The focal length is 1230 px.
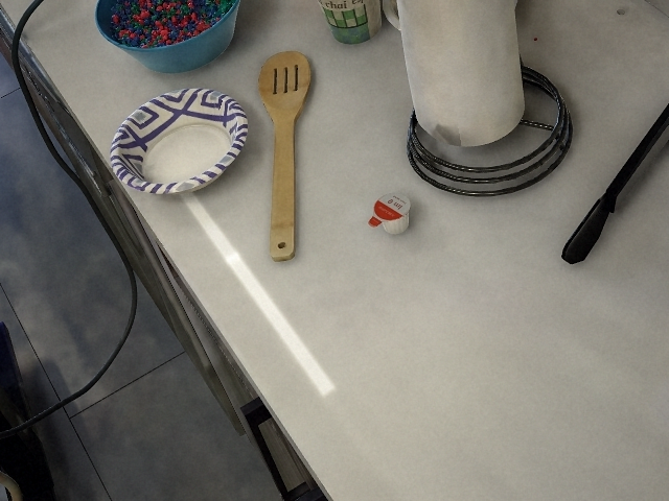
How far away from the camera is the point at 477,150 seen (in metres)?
1.258

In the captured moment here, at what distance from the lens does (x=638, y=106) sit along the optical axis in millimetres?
1252

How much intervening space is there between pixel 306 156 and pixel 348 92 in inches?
3.89

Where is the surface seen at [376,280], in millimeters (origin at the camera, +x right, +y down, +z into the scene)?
(41, 29, 1180)

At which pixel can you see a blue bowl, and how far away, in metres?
(187,50), 1.373 metres

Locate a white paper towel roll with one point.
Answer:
[439,44]

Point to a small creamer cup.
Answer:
(394, 222)

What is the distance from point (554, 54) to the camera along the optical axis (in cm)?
132.3

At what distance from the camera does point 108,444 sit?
2.176 m

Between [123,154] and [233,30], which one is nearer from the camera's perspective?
[123,154]

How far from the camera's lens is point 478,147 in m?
1.261

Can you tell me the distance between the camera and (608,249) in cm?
114.7

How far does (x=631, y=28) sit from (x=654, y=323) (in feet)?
1.268

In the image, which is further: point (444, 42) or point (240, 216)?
point (240, 216)

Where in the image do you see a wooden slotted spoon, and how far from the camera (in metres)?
[282, 233], 1.231 metres

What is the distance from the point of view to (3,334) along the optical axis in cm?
228.7

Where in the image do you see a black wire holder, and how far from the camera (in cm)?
(550, 91), 126.5 cm

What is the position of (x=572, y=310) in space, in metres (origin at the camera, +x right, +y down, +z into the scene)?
(0.215, 0.054, 1.113)

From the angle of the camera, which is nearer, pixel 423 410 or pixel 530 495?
pixel 530 495

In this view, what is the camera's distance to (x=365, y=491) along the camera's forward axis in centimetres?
104.1

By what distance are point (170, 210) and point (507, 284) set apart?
372mm

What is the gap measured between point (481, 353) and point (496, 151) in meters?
0.246
